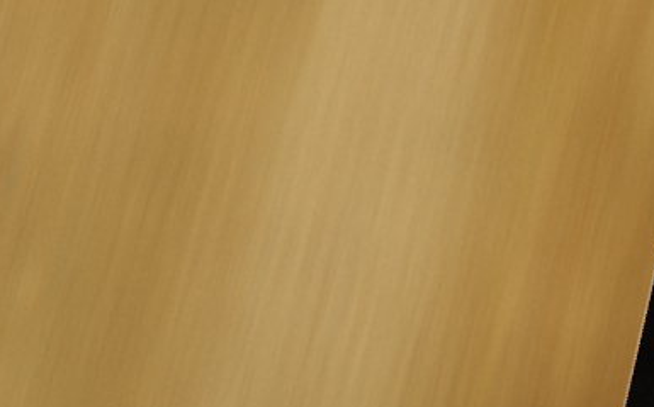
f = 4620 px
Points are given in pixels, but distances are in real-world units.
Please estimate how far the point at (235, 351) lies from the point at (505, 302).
39 mm
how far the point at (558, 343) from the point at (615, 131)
35 mm
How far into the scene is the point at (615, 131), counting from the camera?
661 mm
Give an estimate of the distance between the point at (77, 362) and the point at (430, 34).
72 mm
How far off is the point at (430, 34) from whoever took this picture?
666 mm
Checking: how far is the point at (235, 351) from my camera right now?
643 mm
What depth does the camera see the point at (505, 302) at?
649 mm
